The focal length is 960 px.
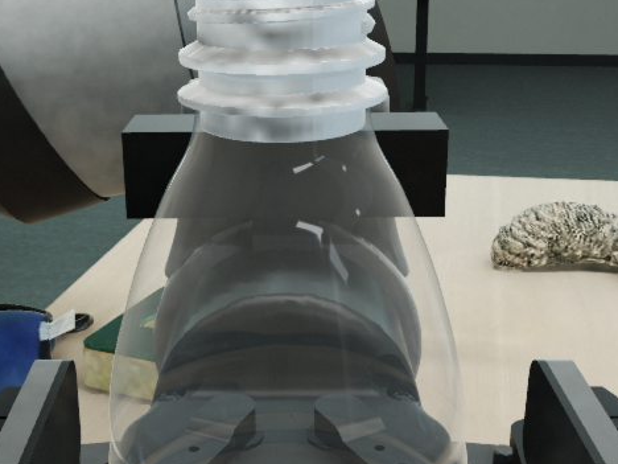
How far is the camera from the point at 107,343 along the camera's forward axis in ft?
1.957

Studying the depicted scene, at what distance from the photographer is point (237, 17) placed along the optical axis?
13.0cm

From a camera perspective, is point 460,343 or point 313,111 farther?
point 460,343

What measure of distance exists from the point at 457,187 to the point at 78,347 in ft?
1.717

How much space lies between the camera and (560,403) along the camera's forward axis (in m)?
0.164

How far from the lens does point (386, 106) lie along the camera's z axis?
290 millimetres

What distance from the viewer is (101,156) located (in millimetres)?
349

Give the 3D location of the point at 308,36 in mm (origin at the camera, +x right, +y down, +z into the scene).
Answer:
(0, -27, 132)

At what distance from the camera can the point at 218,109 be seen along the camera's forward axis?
133 millimetres

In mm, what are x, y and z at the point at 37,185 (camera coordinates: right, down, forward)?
(-101, -17, 353)

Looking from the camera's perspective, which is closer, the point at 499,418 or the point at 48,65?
the point at 48,65

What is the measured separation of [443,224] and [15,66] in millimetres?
640

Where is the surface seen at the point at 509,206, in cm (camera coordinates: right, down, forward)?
(20.2, -2.5, 98.3)

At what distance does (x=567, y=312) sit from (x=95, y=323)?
0.349m

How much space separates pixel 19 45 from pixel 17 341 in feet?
1.088

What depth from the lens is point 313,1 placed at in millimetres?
130

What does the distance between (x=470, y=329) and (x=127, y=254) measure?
1.049ft

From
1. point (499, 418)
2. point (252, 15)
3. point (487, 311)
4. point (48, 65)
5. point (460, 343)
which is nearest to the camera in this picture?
point (252, 15)

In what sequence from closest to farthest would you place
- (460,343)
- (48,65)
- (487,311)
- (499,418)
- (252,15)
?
(252,15)
(48,65)
(499,418)
(460,343)
(487,311)

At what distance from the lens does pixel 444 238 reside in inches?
34.92

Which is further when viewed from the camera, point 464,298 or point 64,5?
point 464,298

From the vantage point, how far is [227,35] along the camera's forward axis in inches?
5.24

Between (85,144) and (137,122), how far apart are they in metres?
0.075
